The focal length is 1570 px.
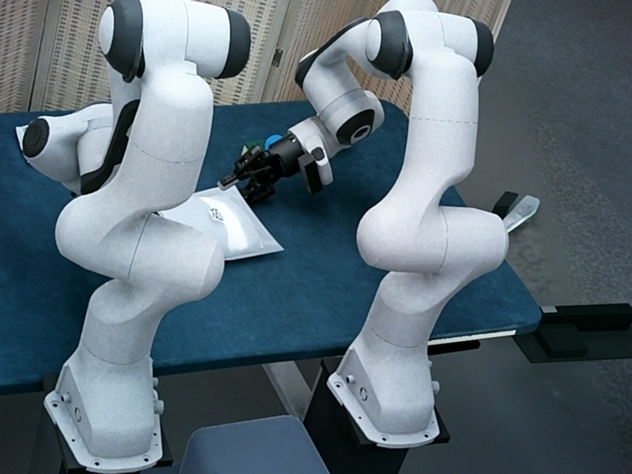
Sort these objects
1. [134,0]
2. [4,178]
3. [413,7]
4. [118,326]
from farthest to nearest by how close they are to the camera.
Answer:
[4,178], [413,7], [118,326], [134,0]

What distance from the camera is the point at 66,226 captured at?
7.544ft

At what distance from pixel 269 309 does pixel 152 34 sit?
31.36 inches

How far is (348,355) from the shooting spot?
2.688m

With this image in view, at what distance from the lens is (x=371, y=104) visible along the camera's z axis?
9.664 feet

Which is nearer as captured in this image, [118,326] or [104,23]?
[104,23]

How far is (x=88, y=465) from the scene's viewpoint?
242.6cm

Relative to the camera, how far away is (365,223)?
2.497m

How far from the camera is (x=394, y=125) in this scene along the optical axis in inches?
133.91

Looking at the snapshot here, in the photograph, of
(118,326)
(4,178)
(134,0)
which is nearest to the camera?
(134,0)

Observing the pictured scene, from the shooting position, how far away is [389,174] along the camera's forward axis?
10.680ft

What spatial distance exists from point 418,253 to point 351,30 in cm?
50.6

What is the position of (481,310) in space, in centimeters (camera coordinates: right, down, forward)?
(31.7, 14.1, 299.3)

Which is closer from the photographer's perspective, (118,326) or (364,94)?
(118,326)

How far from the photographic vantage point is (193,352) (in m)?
2.701

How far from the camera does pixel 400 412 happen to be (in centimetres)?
262.7

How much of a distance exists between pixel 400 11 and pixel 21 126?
2.877 feet

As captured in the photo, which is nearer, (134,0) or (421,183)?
(134,0)

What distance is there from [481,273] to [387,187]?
2.266ft

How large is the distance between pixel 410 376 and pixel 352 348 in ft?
0.369

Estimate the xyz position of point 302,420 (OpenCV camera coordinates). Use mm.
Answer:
(-31, 424, 3619)

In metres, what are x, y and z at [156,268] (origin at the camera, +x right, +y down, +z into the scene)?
(-0.234, 0.047, 2.295)

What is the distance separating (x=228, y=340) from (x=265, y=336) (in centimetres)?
7.1
